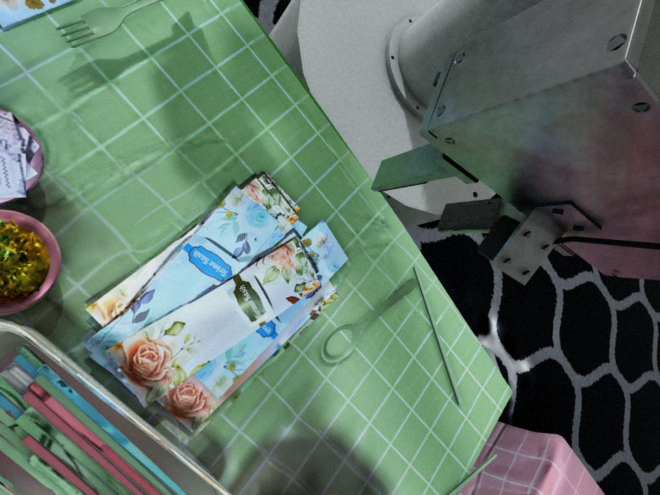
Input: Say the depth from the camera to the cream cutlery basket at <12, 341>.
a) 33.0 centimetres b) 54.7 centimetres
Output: a
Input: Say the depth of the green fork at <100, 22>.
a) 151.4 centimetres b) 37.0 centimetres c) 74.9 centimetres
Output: b
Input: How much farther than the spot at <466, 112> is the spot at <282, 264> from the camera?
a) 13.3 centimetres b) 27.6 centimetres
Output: b
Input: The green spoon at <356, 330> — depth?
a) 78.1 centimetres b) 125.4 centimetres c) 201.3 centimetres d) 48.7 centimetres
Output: d
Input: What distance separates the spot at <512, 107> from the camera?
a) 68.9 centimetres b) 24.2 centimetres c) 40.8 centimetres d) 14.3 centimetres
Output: d
